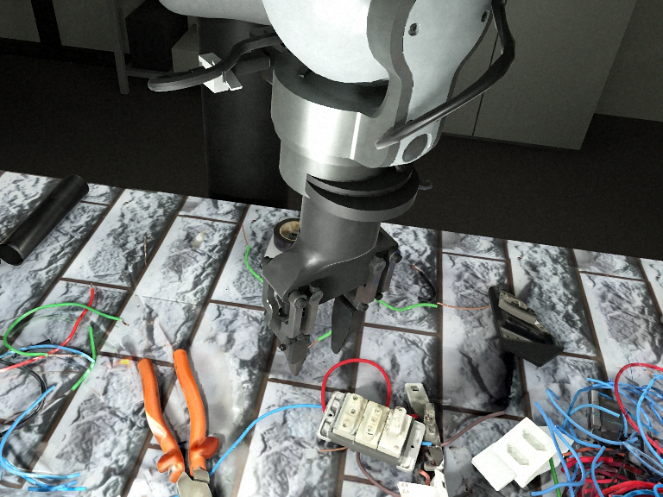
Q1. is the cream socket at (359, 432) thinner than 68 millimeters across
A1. Yep

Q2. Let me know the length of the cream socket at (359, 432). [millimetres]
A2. 97

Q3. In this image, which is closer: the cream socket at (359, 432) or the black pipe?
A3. cream socket

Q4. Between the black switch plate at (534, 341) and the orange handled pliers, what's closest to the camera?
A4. orange handled pliers

